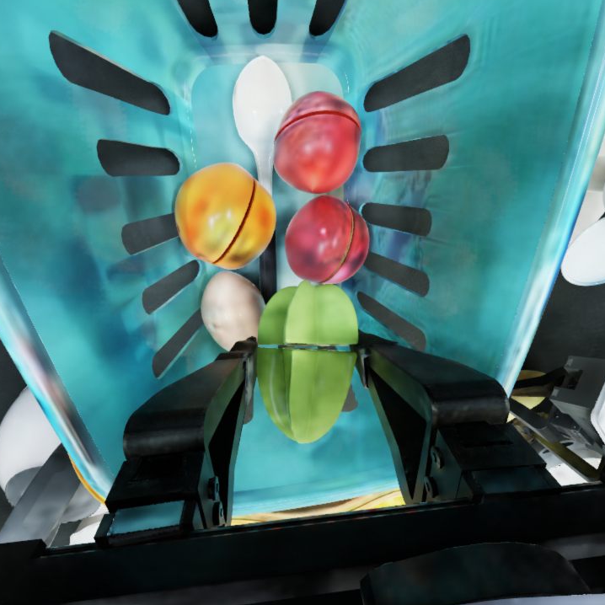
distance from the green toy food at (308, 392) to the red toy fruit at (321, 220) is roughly 9.4 centimetres
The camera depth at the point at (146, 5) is 12.3 centimetres.
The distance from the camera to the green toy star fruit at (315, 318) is 13.3 centimetres.
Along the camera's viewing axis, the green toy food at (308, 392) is 12.9 centimetres out.
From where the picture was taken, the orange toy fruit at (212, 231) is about 14.8 centimetres away.
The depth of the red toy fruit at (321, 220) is 16.4 centimetres.
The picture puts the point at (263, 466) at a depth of 14.6 centimetres.
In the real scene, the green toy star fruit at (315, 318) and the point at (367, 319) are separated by 9.2 centimetres, point to point.
